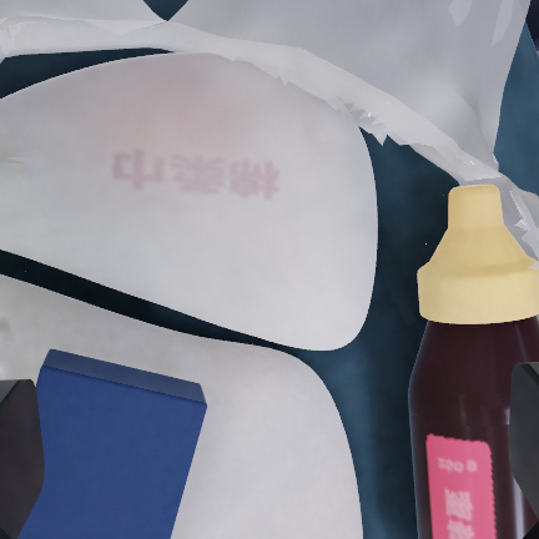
How far does the spot at pixel <411, 402> lie from the point of view of this shot?
A: 1.41 meters
B: 0.65 meters
C: 0.30 meters
D: 3.09 meters
Answer: C
Measure how far the spot at pixel <278, 192> sits above or below the gripper's centerline in the wrist view.
A: 0.02 meters down
B: 0.02 meters up
Answer: B
How far is the spot at pixel <464, 290> from the end effector fingertips?
A: 0.14 meters
B: 0.08 meters
C: 0.23 meters
Answer: A
what's the forward distance to the spot at pixel <278, 192> from the fingertips along the gripper's pointing direction
A: 0.06 meters
B: 0.12 meters
C: 0.01 meters
D: 0.03 meters
Answer: B
For the next grasp on the spot at pixel <411, 402>, shift left or shift right?
A: left
B: right
Answer: B
